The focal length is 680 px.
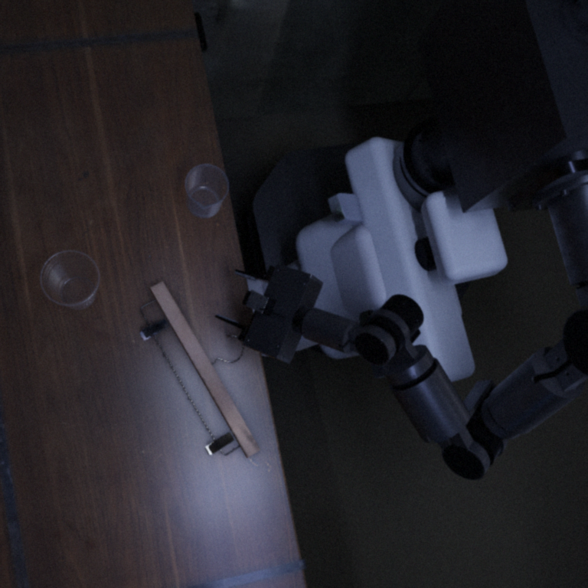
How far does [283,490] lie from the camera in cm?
122.0

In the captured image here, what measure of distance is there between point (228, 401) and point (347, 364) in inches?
40.05

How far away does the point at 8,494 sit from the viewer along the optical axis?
3.708ft

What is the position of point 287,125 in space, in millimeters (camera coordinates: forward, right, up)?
(2322, -22, 578)

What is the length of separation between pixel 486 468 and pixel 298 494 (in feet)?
3.65

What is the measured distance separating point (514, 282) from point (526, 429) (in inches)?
56.91

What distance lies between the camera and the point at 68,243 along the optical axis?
1.23 metres

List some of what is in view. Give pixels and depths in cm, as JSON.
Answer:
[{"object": "clear measuring cup", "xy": [207, 200], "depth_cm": 129.9}, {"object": "wooden bar", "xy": [241, 439], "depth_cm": 121.0}, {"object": "clear container", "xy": [64, 281], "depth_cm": 121.4}]

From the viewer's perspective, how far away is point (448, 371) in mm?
1317

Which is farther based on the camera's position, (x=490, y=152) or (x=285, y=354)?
(x=285, y=354)

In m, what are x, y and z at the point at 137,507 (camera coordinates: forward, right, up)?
(1.166, -0.270, -0.369)

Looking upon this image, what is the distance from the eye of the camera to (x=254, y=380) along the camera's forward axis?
1.25 metres

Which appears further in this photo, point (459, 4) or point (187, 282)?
point (187, 282)

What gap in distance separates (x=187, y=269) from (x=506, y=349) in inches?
55.96

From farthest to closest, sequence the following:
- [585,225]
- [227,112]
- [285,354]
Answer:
[227,112], [285,354], [585,225]

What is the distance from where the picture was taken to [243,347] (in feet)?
4.12

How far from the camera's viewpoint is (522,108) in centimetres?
91.8

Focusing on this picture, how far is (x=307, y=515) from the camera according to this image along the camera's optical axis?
2.07 meters
